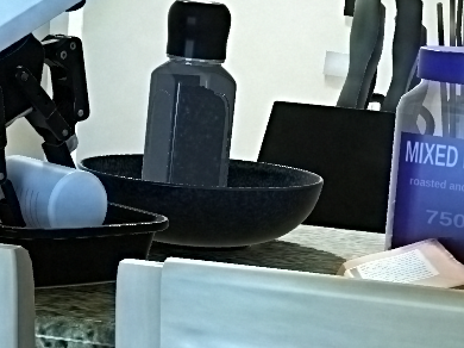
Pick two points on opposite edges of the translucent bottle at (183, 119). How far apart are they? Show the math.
True size ≈ 6.8 cm
Edges: (147, 116), (232, 124)
Size in the image = √((232 - 147)² + (124 - 116)²) = 85 px
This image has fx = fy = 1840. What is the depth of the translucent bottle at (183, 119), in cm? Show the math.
Depth = focal length × true size / size in the image = 1840 × 6.8 / 85 = 147.2 cm
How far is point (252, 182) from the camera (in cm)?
151.5
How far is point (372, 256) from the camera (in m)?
1.275
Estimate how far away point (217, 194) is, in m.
1.344
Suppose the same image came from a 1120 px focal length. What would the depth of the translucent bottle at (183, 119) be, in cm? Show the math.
Depth = focal length × true size / size in the image = 1120 × 6.8 / 85 = 89.6 cm
